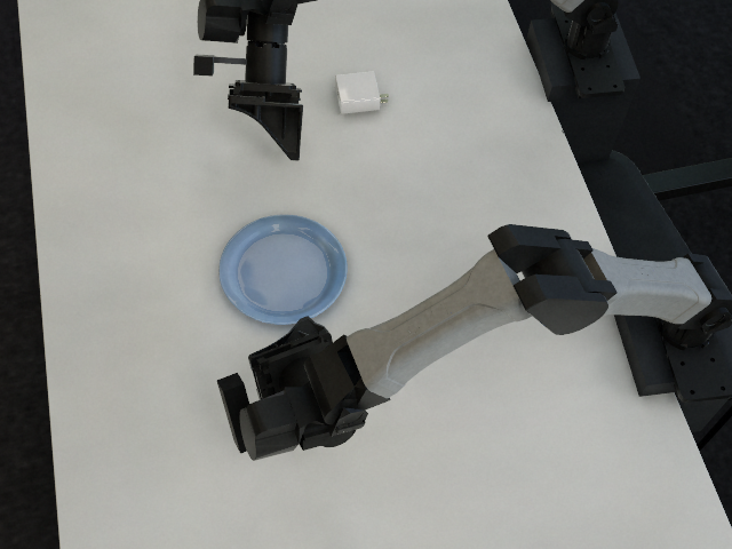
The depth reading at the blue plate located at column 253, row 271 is 4.4 feet.
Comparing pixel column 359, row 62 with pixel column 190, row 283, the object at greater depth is pixel column 359, row 62.
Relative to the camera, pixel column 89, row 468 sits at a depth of 4.0 feet.
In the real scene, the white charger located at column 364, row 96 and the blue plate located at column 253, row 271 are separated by 1.1 feet, point to point.
